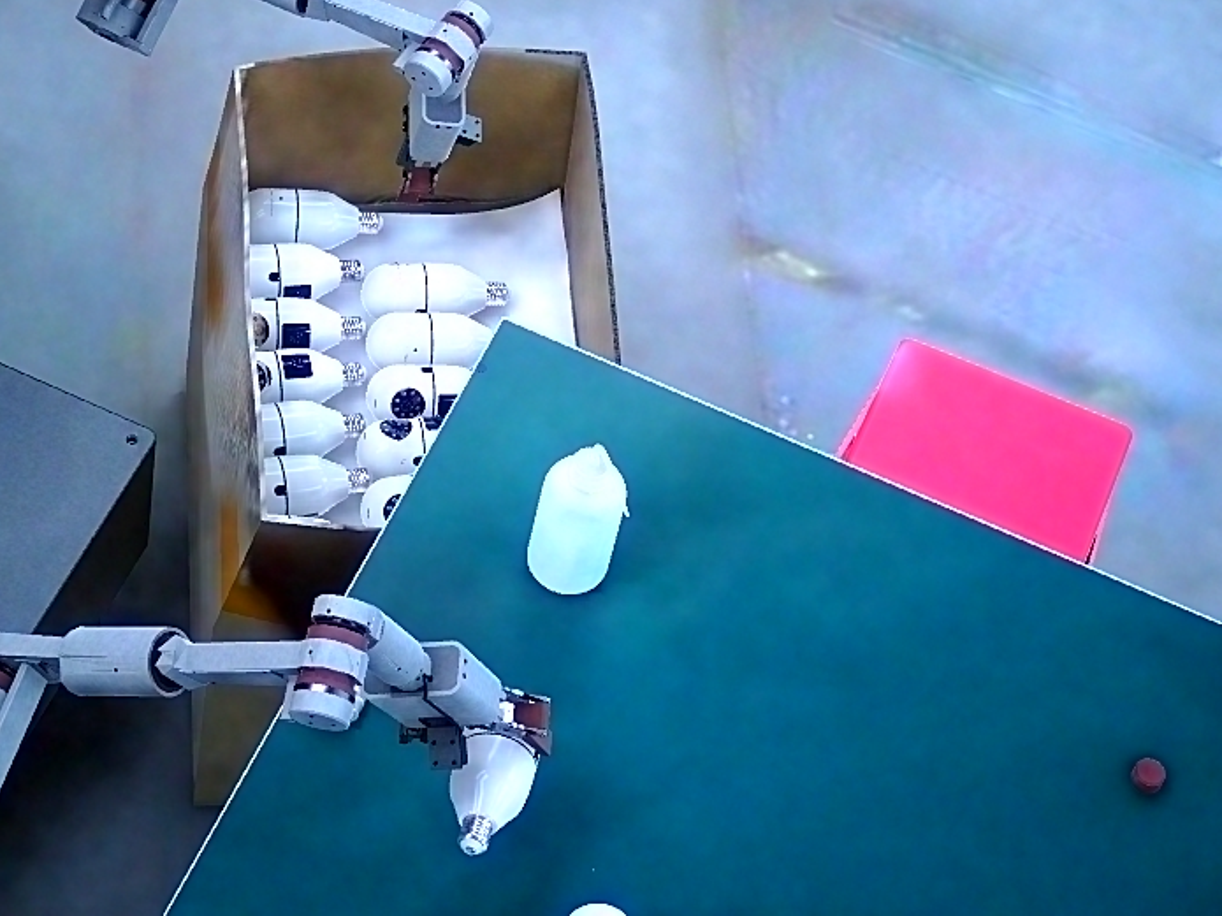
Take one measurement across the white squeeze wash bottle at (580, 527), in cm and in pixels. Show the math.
Real size ~ 7.1 cm
Endpoints: (536, 516), (615, 537)
Apparent size = sqrt((615 - 536)**2 + (537 - 516)**2) = 82 px
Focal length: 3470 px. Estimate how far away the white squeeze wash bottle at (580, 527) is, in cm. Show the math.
Distance from the camera = focal length * real size / apparent size = 3470 * 7.1 / 82 = 300.5 cm
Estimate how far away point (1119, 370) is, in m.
4.20
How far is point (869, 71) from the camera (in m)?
4.44
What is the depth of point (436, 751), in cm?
273.1
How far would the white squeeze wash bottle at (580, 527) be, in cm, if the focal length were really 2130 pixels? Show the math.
Distance from the camera = focal length * real size / apparent size = 2130 * 7.1 / 82 = 184.4 cm
